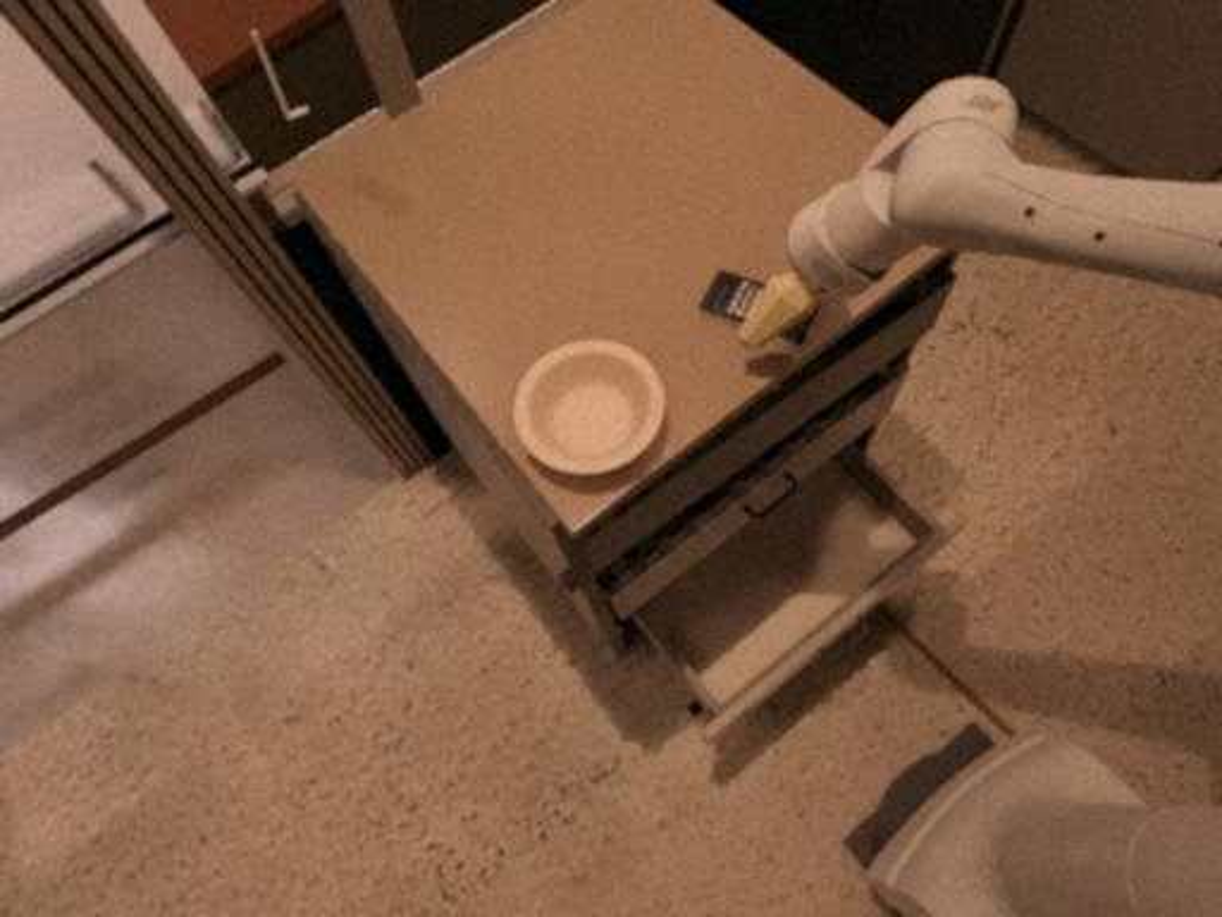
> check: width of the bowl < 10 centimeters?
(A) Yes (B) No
B
